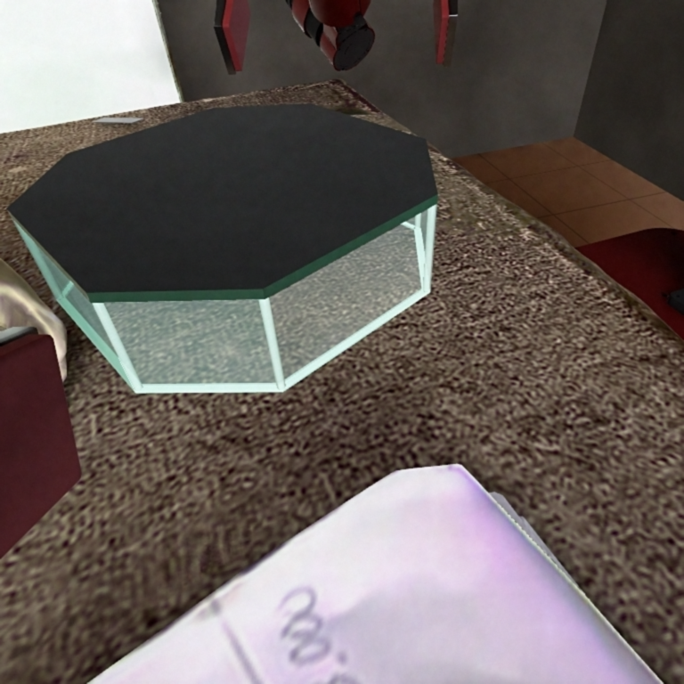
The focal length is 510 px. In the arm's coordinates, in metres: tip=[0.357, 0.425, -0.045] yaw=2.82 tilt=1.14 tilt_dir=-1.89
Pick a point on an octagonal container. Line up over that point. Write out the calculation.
Octagonal container: at (106, 224)
Where the gripper would land: (381, 552)
Error right in the picture ~ -0.087 m
Error up in the picture ~ 0.094 m
Picture right, in the arm's axes = (cos(yaw), sin(yaw)) = (cos(2.82), sin(2.82)) = (-0.949, 0.316)
Picture up, in the arm's axes = (-sin(yaw), cos(yaw)) = (-0.316, -0.949)
Move = error right * picture right + error up * picture up = -0.087 * (-0.949, 0.316) + 0.094 * (-0.316, -0.949) = (0.053, -0.117) m
Target = tip + move = (0.357, 0.425) + (0.053, -0.117) = (0.410, 0.308) m
Length of the move = sqrt(0.053**2 + (-0.117)**2) = 0.128 m
Lined up before moving (within 0.02 m)? 0.128 >= 0.02, so no
